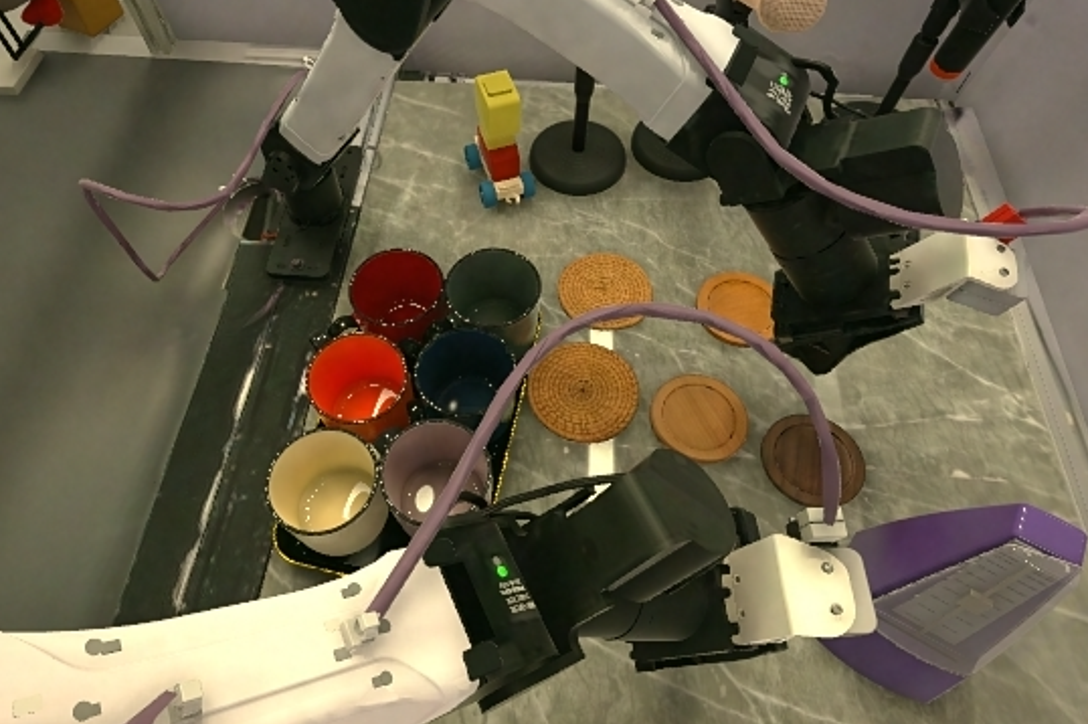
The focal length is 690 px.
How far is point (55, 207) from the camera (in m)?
0.827
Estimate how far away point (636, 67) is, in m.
0.417
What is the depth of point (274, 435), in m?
0.666
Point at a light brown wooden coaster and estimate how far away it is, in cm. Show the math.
Pixel: (696, 419)
Opposite edges: (655, 395), (745, 440)
Size in pixels = √((745 − 655)² + (440 − 395)²) = 101 px
Physical size ≈ 9.0 cm
Depth = focal length × physical size / size in pixels = 690 × 9.0 / 101 = 61.5 cm
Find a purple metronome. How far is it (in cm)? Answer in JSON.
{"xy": [937, 547], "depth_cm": 46.6}
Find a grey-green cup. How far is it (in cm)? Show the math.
Pixel: (502, 286)
Opposite edges: (445, 293), (539, 310)
Size in pixels = √((539 − 445)² + (310 − 293)²) = 96 px
Physical size ≈ 9.2 cm
Depth = focal length × physical size / size in pixels = 690 × 9.2 / 96 = 66.1 cm
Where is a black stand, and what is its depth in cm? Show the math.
Pixel: (565, 168)
Opposite edges: (556, 123), (626, 165)
Size in pixels = √((626 − 556)² + (165 − 123)²) = 82 px
Physical size ≈ 10.5 cm
Depth = focal length × physical size / size in pixels = 690 × 10.5 / 82 = 88.4 cm
